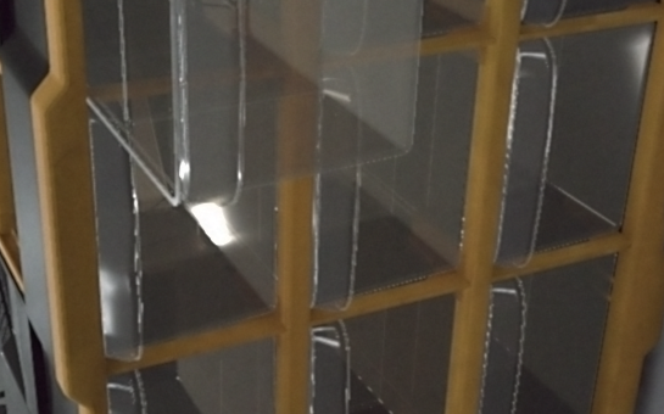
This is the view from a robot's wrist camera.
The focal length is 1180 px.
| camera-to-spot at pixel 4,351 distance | 60.7 centimetres |
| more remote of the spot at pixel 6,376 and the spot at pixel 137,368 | the spot at pixel 6,376 |
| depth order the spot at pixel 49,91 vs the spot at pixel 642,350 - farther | the spot at pixel 642,350 |
